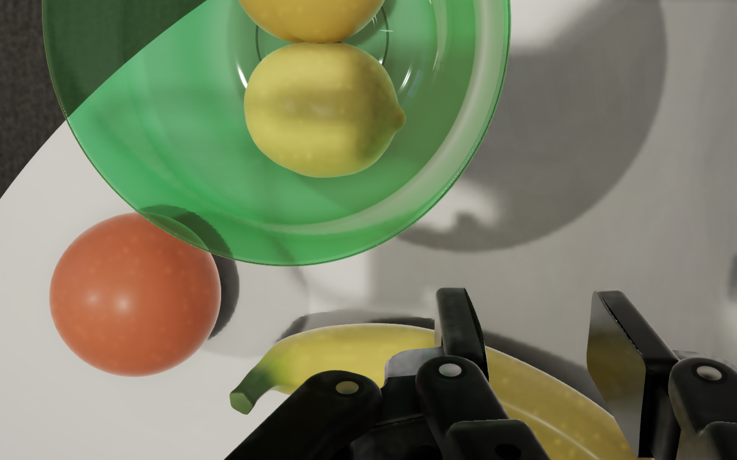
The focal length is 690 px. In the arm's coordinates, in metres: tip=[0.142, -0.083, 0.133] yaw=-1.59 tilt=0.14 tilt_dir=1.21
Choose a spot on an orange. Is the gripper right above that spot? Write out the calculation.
Orange: pixel (132, 324)
Going straight down, the gripper lands at: (504, 191)
Gap right in the image ≈ -0.144 m
Gap up in the image ≈ -0.042 m
Image right, in the arm's axes = (cos(yaw), sin(yaw)) = (cos(-1.59), sin(-1.59)) = (-0.019, -1.000)
Image up, in the arm's axes = (-sin(yaw), cos(yaw)) = (1.000, -0.019)
Move = gap right · image right + gap up · image up = -0.144 · (-0.019, -1.000) + (-0.042) · (1.000, -0.019) = (-0.039, 0.145) m
Goal = tip + move = (0.142, -0.083) + (-0.039, 0.145) = (0.103, 0.062) m
Length of the move = √((-0.039)² + 0.145²) = 0.150 m
Lined up (within 0.02 m)? 0.150 ≥ 0.02, so no
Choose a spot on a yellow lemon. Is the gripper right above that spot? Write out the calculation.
Yellow lemon: pixel (318, 91)
Going straight down, the gripper lands at: (504, 191)
Gap right in the image ≈ -0.070 m
Gap up in the image ≈ 0.048 m
Image right, in the arm's axes = (cos(yaw), sin(yaw)) = (cos(-1.59), sin(-1.59)) = (-0.019, -1.000)
Image up, in the arm's axes = (-sin(yaw), cos(yaw)) = (1.000, -0.019)
Move = gap right · image right + gap up · image up = -0.070 · (-0.019, -1.000) + 0.048 · (1.000, -0.019) = (0.049, 0.069) m
Goal = tip + move = (0.142, -0.083) + (0.049, 0.069) = (0.191, -0.014) m
Length of the move = √(0.049² + 0.069²) = 0.085 m
Lined up (within 0.02 m)? 0.085 ≥ 0.02, so no
